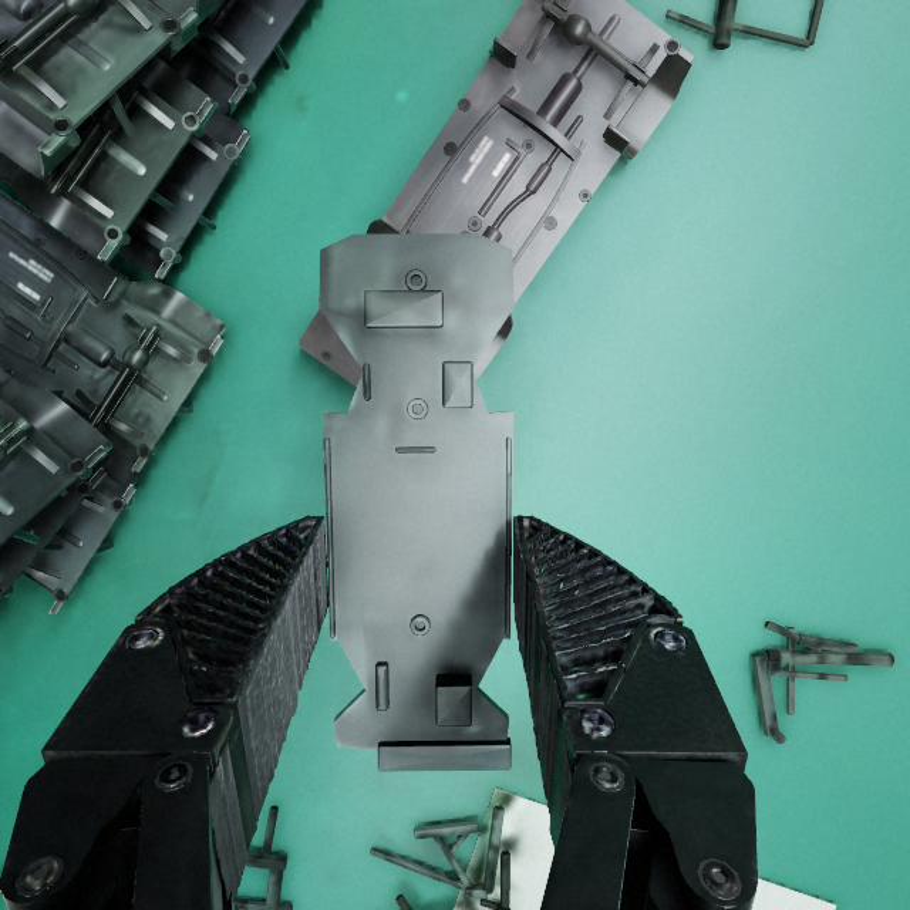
What's your best estimate of how long the flat grey chassis at (408,447) is in centimetres? Use a full sentence.
Answer: The longest side of the flat grey chassis at (408,447) is approximately 13.3 cm.
Jaw opening for the flat grey chassis at (408,447) in centimetres? Use a full sentence.
Answer: Edge to edge, the flat grey chassis at (408,447) spans 4.6 cm.
